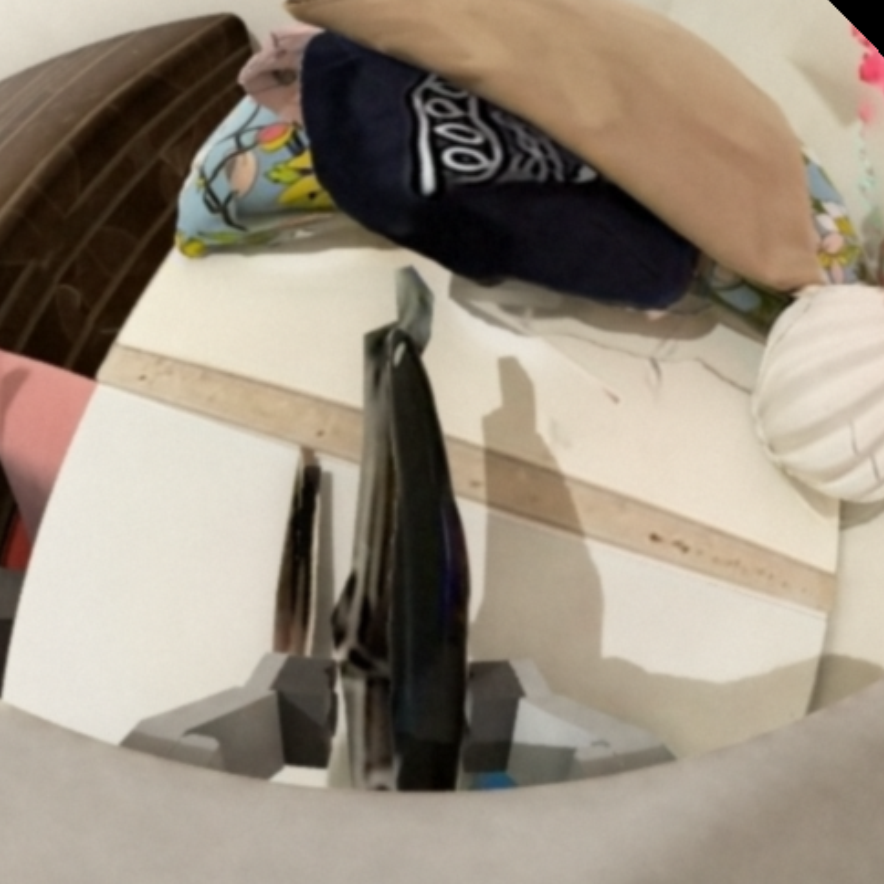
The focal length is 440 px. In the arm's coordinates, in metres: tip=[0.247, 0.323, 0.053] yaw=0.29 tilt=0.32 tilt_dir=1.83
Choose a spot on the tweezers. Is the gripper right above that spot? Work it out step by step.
Tweezers: pixel (304, 532)
Where the gripper would land: (396, 658)
Offset right in the image: about -0.028 m
Offset up in the image: about 0.035 m
Image right, in the arm's axes = (cos(yaw), sin(yaw)) = (cos(0.29), sin(0.29)) = (0.958, 0.286)
Image up, in the arm's axes = (-sin(yaw), cos(yaw)) = (-0.286, 0.958)
Move = offset right * image right + offset up * image up = -0.028 * (0.958, 0.286) + 0.035 * (-0.286, 0.958) = (-0.037, 0.026) m
New position = tip + move = (0.247, 0.323) + (-0.037, 0.026) = (0.210, 0.349) m
Distance to move = sqrt((-0.037)^2 + 0.026^2) = 0.045 m
Lined up (within 0.02 m)? 0.045 >= 0.02, so no
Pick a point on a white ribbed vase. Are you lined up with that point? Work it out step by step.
White ribbed vase: pixel (835, 433)
Where the gripper would land: (396, 658)
Offset right in the image: about 0.138 m
Offset up in the image: about 0.062 m
Image right, in the arm's axes = (cos(yaw), sin(yaw)) = (cos(0.29), sin(0.29)) = (0.958, 0.286)
Image up, in the arm's axes = (-sin(yaw), cos(yaw)) = (-0.286, 0.958)
Move = offset right * image right + offset up * image up = 0.138 * (0.958, 0.286) + 0.062 * (-0.286, 0.958) = (0.114, 0.099) m
New position = tip + move = (0.247, 0.323) + (0.114, 0.099) = (0.361, 0.422) m
Distance to move = sqrt(0.114^2 + 0.099^2) = 0.151 m
Lined up (within 0.02 m)? 0.151 >= 0.02, so no
